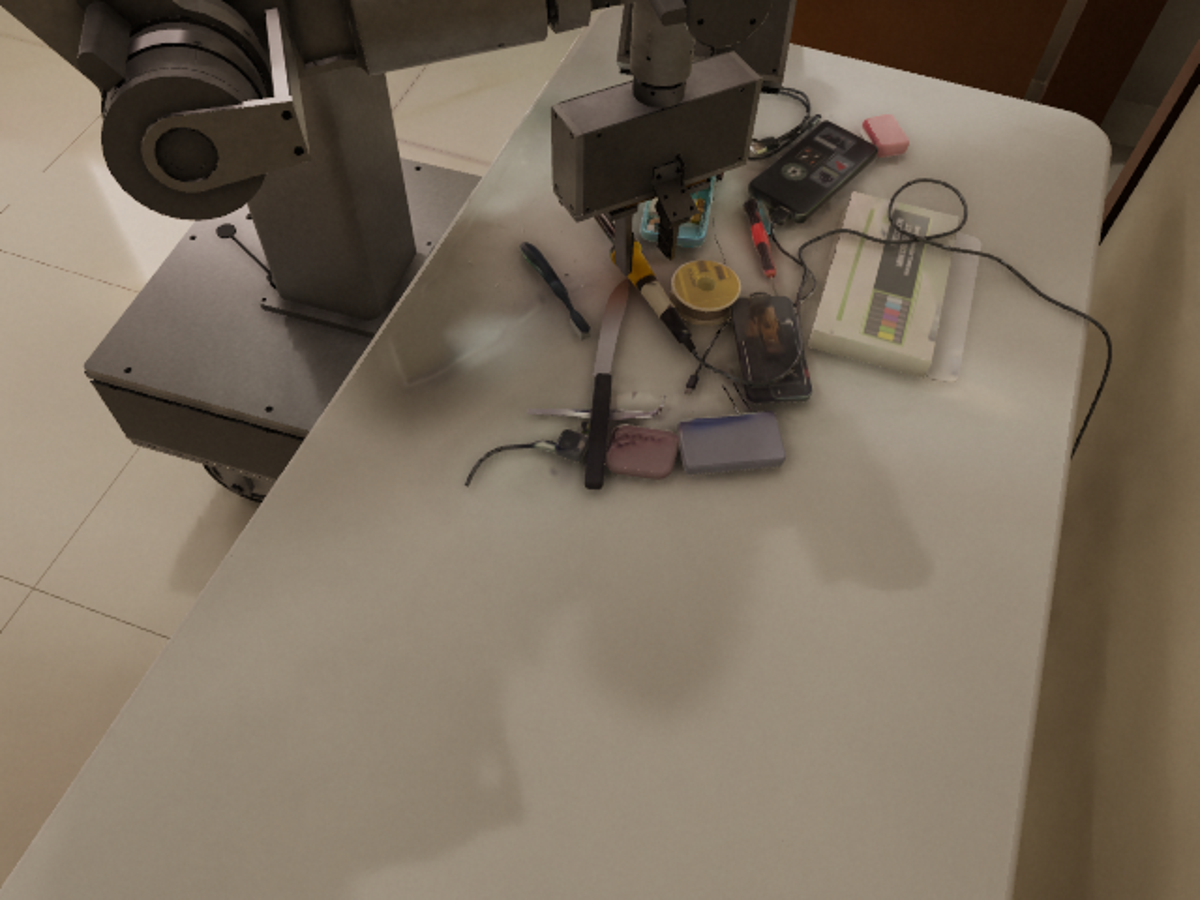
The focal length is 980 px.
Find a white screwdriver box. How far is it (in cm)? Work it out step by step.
Pixel: (899, 325)
Opposite edges: (825, 287), (969, 320)
Apparent size = sqrt((969 - 825)**2 + (320 - 287)**2) = 148 px
Physical size ~ 14.1 cm
Distance = focal length * physical size / apparent size = 980 * 14.1 / 148 = 93.4 cm
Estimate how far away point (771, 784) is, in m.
0.671
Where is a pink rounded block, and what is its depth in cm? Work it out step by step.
Pixel: (627, 460)
Opposite edges: (607, 447), (676, 457)
Apparent size = sqrt((676 - 607)**2 + (457 - 447)**2) = 70 px
Physical size ~ 5.7 cm
Distance = focal length * physical size / apparent size = 980 * 5.7 / 70 = 79.8 cm
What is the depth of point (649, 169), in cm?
78.5
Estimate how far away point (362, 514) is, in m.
0.781
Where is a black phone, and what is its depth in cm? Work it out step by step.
Pixel: (769, 342)
Opposite edges: (735, 342), (796, 331)
Apparent size = sqrt((796 - 735)**2 + (342 - 331)**2) = 62 px
Physical size ~ 5.8 cm
Distance = focal length * physical size / apparent size = 980 * 5.8 / 62 = 91.7 cm
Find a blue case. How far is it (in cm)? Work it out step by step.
Pixel: (765, 449)
Opposite edges: (678, 448), (781, 438)
Apparent size = sqrt((781 - 678)**2 + (448 - 438)**2) = 103 px
Physical size ~ 8.7 cm
Distance = focal length * physical size / apparent size = 980 * 8.7 / 103 = 82.8 cm
